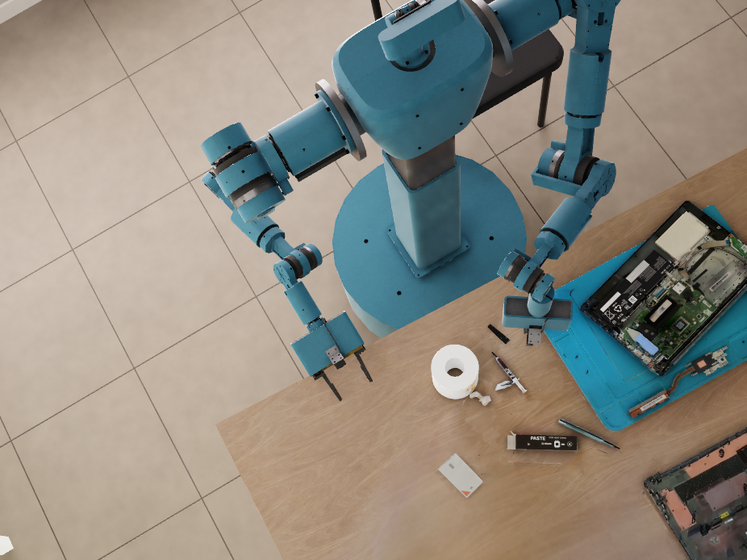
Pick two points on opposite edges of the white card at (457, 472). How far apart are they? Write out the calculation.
True size ≈ 8.8 cm
Endpoints: (446, 461), (475, 489)
Size in pixels = √((475 - 446)² + (489 - 461)²) = 40 px
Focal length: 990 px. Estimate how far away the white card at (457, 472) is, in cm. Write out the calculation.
Depth = focal length × true size / size in pixels = 990 × 8.8 / 40 = 217.8 cm
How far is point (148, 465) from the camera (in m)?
3.044
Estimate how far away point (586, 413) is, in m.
2.192
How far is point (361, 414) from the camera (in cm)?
225.5
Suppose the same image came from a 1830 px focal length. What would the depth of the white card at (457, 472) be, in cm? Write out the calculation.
Depth = focal length × true size / size in pixels = 1830 × 8.8 / 40 = 402.6 cm
